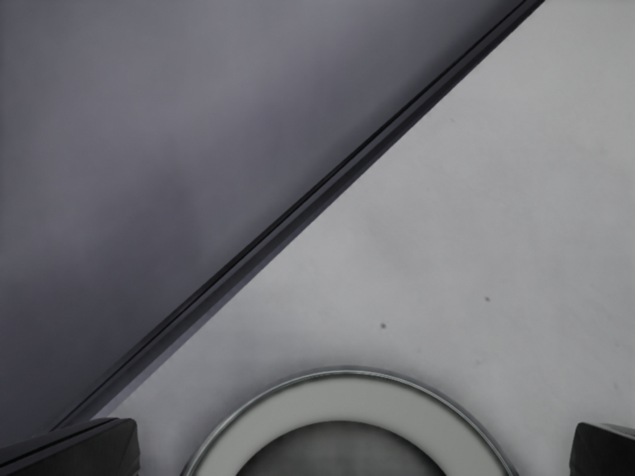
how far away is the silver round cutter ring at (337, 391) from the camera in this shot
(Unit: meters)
0.121
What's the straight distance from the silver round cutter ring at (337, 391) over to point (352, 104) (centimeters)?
10.0
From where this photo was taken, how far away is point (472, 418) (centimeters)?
11.0
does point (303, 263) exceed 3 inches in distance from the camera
Yes.
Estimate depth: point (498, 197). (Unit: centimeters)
17.1
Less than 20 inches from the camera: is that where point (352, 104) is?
Yes.
